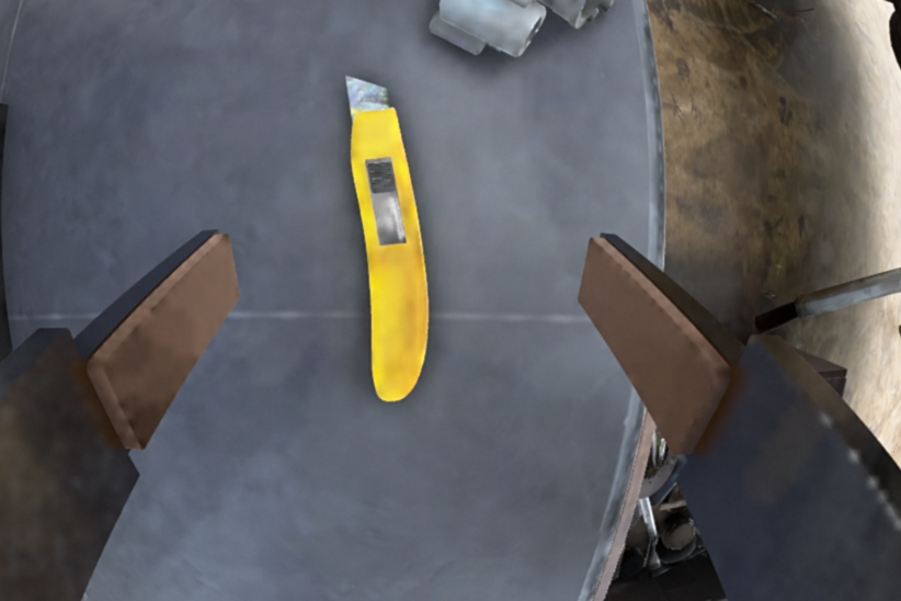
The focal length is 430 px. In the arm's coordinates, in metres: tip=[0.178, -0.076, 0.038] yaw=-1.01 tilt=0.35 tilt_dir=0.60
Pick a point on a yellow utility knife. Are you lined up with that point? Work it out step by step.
Yellow utility knife: at (379, 134)
Going straight down, the gripper lands at: (410, 252)
Gap right in the image ~ -0.013 m
Gap up in the image ~ 0.052 m
Image right, in the arm's axes = (cos(yaw), sin(yaw)) = (cos(-1.01), sin(-1.01)) = (0.532, -0.847)
Image up, in the arm's axes = (-sin(yaw), cos(yaw)) = (0.847, 0.532)
Move = gap right * image right + gap up * image up = -0.013 * (0.532, -0.847) + 0.052 * (0.847, 0.532) = (0.037, 0.039) m
New position = tip + move = (0.178, -0.076) + (0.037, 0.039) = (0.215, -0.037) m
Distance to move = sqrt(0.037**2 + 0.039**2) = 0.054 m
Lined up (within 0.02 m)? 0.054 >= 0.02, so no
